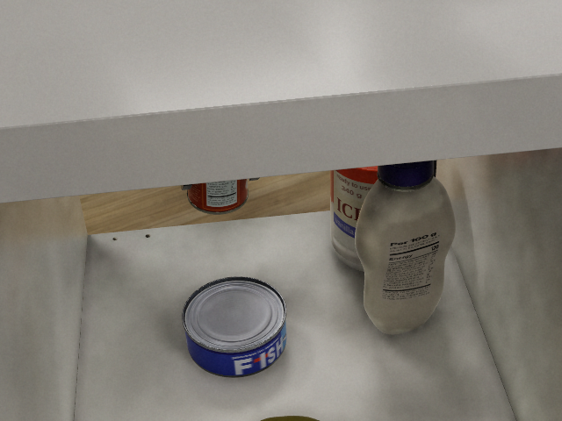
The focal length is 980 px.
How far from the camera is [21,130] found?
0.403 meters

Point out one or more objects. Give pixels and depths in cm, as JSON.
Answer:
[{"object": "blue can", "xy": [246, 307], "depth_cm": 80.2}]

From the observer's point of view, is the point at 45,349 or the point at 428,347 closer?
the point at 45,349

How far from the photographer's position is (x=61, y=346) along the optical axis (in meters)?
0.740

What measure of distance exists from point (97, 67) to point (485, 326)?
0.472m

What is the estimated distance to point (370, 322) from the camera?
826mm

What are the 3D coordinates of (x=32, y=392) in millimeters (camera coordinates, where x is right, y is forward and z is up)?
(-158, 621, -116)

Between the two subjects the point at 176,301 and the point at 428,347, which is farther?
the point at 176,301

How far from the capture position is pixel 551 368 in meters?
0.643

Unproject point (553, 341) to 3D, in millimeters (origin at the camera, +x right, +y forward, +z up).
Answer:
(175, 632, -84)

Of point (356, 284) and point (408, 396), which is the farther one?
point (356, 284)

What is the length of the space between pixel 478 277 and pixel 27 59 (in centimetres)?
47.6

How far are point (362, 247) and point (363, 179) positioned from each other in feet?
0.254

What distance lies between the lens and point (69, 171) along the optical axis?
0.418 meters

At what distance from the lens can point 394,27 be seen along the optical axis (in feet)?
1.480

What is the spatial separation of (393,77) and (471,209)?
409 mm

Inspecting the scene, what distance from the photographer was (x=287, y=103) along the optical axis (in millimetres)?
408

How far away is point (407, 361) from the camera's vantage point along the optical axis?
2.590ft
